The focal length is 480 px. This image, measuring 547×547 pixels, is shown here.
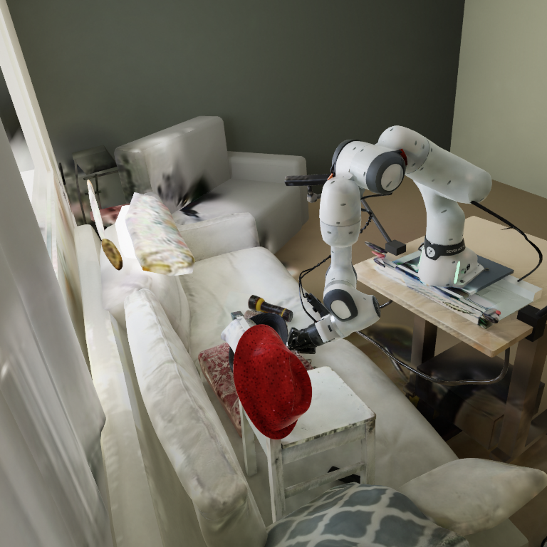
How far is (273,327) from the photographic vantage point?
1700mm

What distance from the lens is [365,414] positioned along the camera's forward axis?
1217mm

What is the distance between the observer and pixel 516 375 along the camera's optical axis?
165.7 cm

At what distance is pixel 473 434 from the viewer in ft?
6.179

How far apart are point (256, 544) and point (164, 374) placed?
483 mm

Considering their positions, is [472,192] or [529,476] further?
[472,192]

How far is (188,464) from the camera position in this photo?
103.6cm

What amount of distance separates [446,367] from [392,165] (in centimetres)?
119.5

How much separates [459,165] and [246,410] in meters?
0.869

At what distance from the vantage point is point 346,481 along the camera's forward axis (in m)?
1.356

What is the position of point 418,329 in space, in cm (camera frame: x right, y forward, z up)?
(61.7, 202.4, -23.8)

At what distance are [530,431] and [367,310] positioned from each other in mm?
1057

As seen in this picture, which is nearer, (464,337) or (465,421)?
(464,337)

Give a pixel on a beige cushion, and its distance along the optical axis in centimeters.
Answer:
(466, 503), 102.0 centimeters

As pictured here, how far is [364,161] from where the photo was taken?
1176 millimetres

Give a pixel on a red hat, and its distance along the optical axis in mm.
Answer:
(261, 375), 1016 mm

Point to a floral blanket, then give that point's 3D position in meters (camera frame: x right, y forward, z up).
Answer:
(139, 237), at (-0.528, 1.868, 0.141)

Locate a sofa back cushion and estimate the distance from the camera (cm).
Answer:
(179, 399), 120.0 cm

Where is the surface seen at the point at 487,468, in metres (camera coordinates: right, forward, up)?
(0.496, 1.100, -0.451)

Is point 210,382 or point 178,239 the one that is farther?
point 178,239

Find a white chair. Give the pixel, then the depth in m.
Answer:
(327, 408), 1.250 m

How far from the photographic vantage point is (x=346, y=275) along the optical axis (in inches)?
56.24
